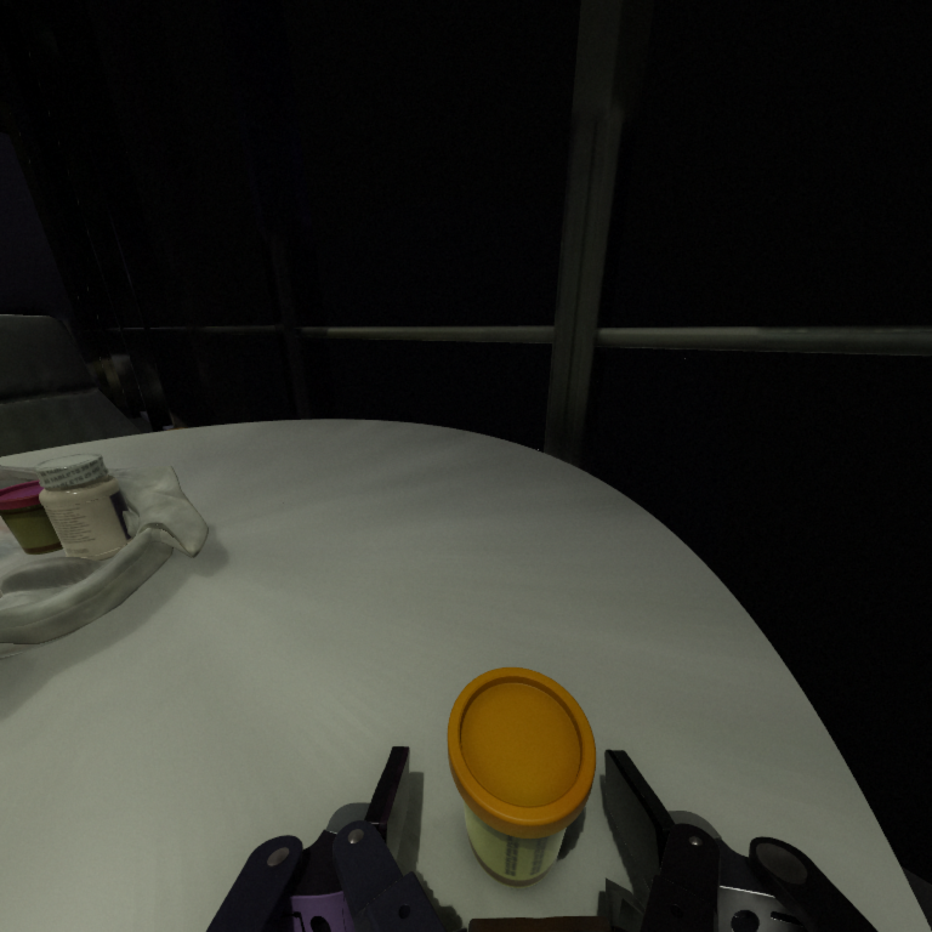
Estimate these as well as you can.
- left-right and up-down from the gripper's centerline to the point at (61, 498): Left 330 mm, then up 116 mm
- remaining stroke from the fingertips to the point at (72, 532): 122 mm
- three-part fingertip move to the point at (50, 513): Left 343 mm, then up 104 mm, then forward 114 mm
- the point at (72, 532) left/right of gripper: Left
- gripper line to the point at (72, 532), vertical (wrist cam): Up 89 mm
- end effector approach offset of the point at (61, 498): 108 mm
